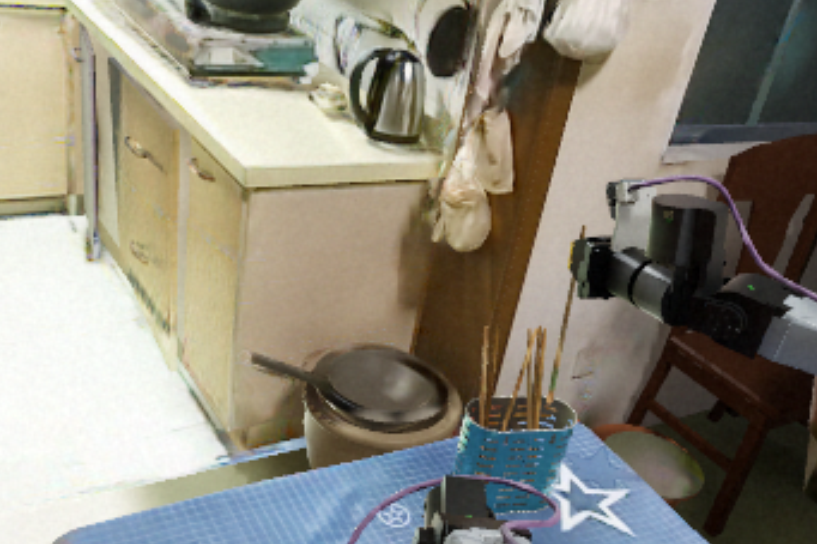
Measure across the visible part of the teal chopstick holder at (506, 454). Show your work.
Actual span ≈ 14.5 cm
Edge pixels: (462, 426), (565, 451)
Apparent span = √((565 − 462)² + (451 − 426)²) = 106 px
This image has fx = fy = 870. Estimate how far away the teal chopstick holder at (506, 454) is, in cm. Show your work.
Depth = focal length × actual span ÷ apparent span = 870 × 14.5 ÷ 106 = 119.0 cm
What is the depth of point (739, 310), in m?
0.822
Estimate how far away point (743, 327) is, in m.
0.825
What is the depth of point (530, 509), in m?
1.201
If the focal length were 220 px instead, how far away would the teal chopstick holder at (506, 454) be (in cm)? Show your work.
Depth = focal length × actual span ÷ apparent span = 220 × 14.5 ÷ 106 = 30.1 cm
